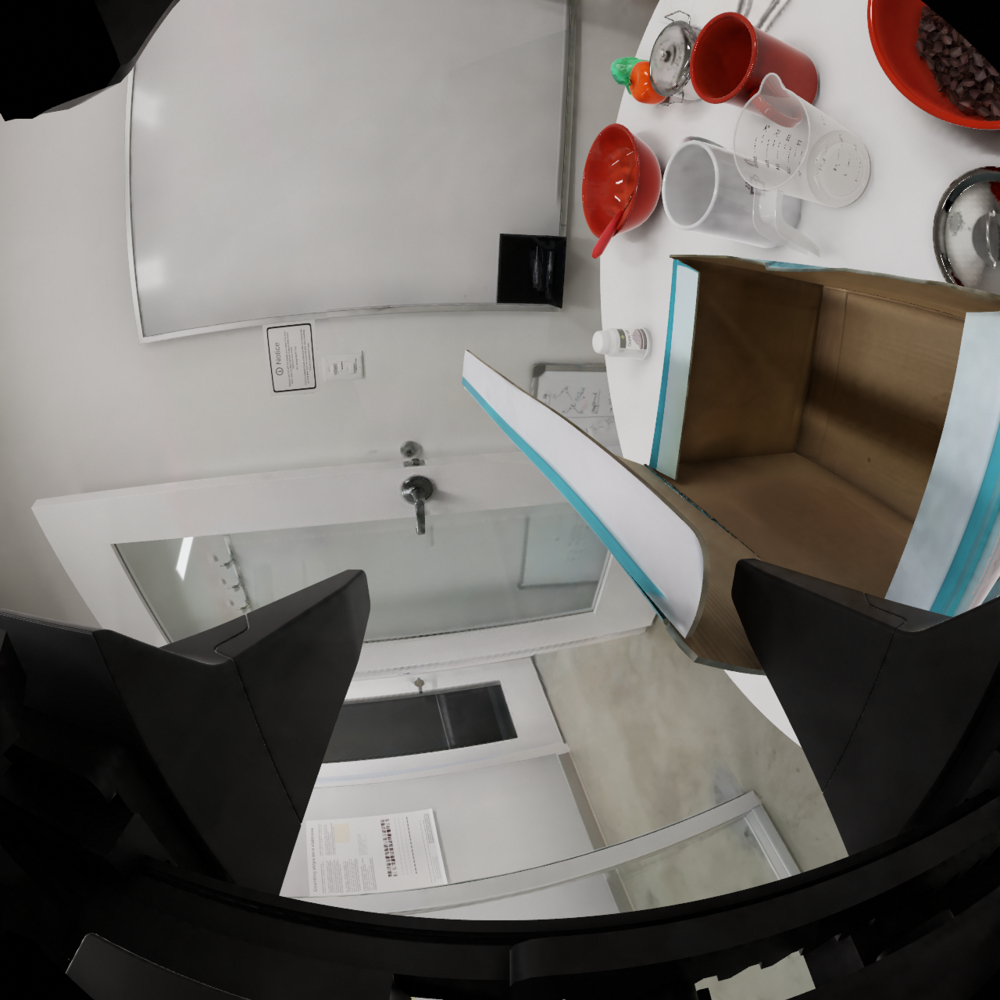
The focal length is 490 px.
In order to align with the clear measuring cup seen at x=764, y=154, should the arm translate left or right?
right
In order to align with point x=691, y=297, should the arm translate left or right?
right
In order to align with point x=744, y=394, should the arm translate left or right?
right
In order to align with point x=819, y=260, should the arm translate left or right?
right
vertical offset, wrist-cam image, gripper line to the clear measuring cup seen at x=764, y=154
228 millimetres up
I want to point straight at point x=744, y=394. In my camera view, up or down?
up
